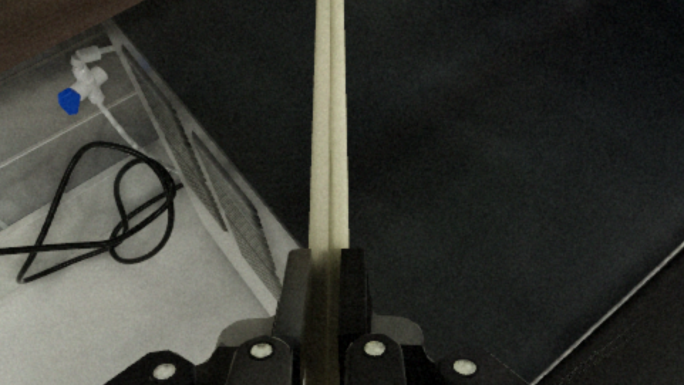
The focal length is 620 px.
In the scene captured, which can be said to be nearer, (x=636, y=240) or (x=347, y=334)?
(x=347, y=334)

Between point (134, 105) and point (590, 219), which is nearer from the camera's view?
point (590, 219)

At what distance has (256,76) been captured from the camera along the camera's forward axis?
462 mm

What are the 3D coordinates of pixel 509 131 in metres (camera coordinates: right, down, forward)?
(0.117, -0.043, 0.430)

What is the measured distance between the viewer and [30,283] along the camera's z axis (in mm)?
877

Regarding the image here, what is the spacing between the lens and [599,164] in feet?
1.359

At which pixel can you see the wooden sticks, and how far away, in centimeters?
(337, 237), 17.6 centimeters

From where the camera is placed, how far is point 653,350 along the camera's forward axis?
355 mm

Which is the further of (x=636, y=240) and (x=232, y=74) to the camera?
(x=232, y=74)

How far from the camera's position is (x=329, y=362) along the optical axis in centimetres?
16.0

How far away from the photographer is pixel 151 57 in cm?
47.5

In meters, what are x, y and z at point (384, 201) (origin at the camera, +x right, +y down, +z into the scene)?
(0.028, 0.006, 0.406)

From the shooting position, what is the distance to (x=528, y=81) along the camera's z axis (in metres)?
0.451

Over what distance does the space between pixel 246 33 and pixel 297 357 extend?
385 mm

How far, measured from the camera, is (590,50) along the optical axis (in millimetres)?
463

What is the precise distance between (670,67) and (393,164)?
22.3cm

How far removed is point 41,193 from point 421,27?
0.555 meters

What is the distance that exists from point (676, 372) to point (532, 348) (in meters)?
0.082
